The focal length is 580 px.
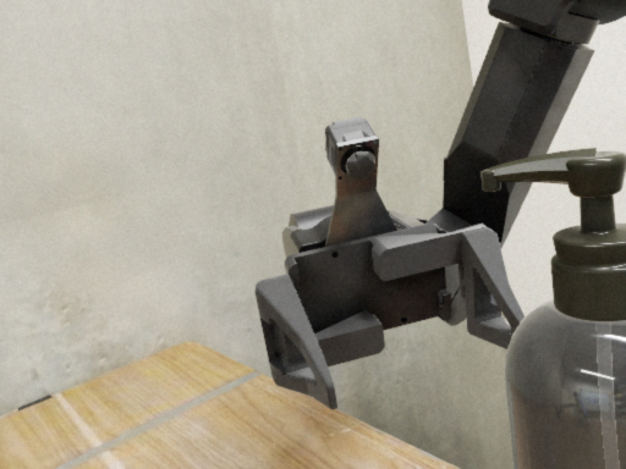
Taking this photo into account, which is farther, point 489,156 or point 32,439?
point 32,439

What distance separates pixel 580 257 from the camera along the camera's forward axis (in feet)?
0.571

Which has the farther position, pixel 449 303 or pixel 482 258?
pixel 449 303

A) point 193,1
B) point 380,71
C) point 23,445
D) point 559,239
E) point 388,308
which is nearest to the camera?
point 559,239

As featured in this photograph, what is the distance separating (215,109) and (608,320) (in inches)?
34.37

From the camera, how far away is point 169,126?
92.9cm

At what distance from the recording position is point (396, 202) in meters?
1.227

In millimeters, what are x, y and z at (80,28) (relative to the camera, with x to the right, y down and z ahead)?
(-339, -300, 844)

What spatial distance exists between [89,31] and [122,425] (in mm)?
560

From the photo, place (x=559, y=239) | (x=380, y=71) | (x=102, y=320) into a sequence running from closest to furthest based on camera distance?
(x=559, y=239) < (x=102, y=320) < (x=380, y=71)

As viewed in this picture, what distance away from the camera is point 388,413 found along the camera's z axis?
124.2 cm

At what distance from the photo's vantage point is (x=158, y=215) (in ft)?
3.038

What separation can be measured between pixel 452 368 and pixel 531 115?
2.973 feet

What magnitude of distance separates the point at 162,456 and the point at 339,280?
1.255ft

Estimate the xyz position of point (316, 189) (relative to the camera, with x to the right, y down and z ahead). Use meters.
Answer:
(0.006, -0.085, 1.103)

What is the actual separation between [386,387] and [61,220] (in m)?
0.741

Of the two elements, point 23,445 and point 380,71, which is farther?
point 380,71

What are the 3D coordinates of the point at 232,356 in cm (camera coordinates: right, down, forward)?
(-14.0, 21.3, 101.7)

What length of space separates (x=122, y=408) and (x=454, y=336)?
83.1cm

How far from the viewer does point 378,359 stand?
1.218 metres

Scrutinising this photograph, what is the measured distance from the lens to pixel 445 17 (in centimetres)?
128.5

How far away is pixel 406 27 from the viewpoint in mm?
1218

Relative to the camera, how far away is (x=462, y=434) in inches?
54.69
